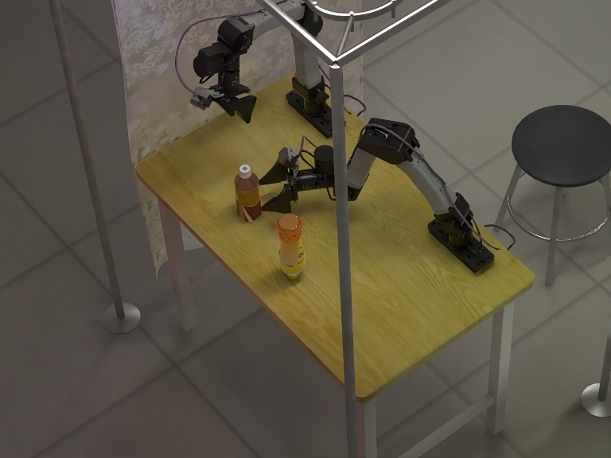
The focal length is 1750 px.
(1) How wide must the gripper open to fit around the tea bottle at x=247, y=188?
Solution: Roughly 0.07 metres
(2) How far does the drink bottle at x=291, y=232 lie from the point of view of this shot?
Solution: Roughly 4.42 metres
